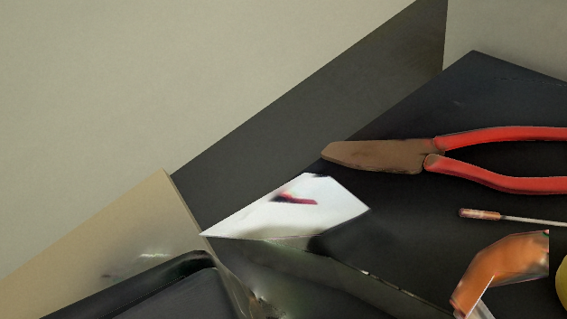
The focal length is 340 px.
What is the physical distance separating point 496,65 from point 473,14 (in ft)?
0.166

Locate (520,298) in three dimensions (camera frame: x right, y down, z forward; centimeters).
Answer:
(13.0, 7.7, 18.8)

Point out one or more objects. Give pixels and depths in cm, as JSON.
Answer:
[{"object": "bent orange strip", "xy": [510, 255], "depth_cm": 15.1}, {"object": "small precision screwdriver", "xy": [486, 214], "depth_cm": 21.6}, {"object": "white card", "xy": [289, 214], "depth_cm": 26.0}, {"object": "red handled pliers", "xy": [359, 154], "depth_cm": 27.1}]

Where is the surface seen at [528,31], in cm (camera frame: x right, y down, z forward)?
(19.5, -10.2, 27.3)

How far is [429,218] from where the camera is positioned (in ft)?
0.756

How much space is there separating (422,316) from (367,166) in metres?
0.108

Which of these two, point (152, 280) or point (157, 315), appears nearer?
point (157, 315)

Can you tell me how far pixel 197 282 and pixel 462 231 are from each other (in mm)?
166

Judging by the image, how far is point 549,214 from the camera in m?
0.210

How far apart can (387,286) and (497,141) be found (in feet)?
0.445

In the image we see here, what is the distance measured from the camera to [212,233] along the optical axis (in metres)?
0.270

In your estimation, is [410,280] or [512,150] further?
[512,150]

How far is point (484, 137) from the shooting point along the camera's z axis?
0.812 feet

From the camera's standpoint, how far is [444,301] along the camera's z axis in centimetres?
19.8

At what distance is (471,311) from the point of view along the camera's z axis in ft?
0.498

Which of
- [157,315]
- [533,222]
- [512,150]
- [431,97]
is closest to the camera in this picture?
[157,315]

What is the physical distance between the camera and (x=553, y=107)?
25.5 centimetres

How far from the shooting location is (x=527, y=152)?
0.239 meters
